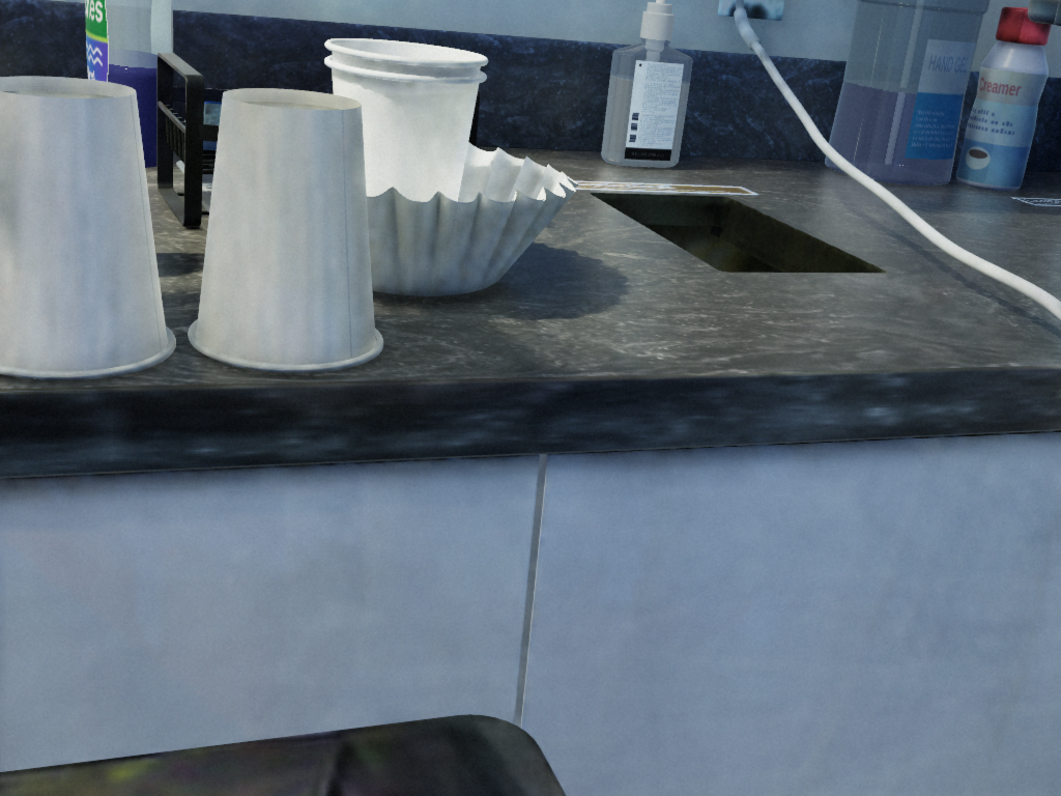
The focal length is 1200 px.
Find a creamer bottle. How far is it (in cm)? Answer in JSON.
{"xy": [980, 160], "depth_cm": 116.5}
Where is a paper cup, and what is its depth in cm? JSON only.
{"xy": [259, 226], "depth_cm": 50.0}
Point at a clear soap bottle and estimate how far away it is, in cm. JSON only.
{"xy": [639, 79], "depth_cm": 106.3}
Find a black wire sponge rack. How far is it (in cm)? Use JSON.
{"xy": [170, 123], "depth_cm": 77.2}
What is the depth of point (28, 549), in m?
0.501
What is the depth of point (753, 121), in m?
1.203
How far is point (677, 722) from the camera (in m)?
0.652
